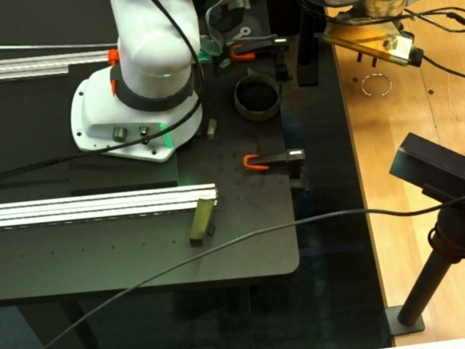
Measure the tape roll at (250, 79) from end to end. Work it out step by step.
Physical span ≈ 8.7 cm
Edge pixels: (235, 86), (279, 107)
Apparent span = √((279 - 235)² + (107 - 86)²) = 49 px
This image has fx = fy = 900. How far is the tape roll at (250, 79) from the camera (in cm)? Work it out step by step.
Distance = focal length × physical span / apparent span = 900 × 8.7 / 49 = 159.8 cm
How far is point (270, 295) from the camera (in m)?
2.29
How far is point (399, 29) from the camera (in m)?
1.43
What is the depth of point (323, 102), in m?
2.58
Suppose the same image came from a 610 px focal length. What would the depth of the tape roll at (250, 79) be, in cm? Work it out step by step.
Distance = focal length × physical span / apparent span = 610 × 8.7 / 49 = 108.3 cm
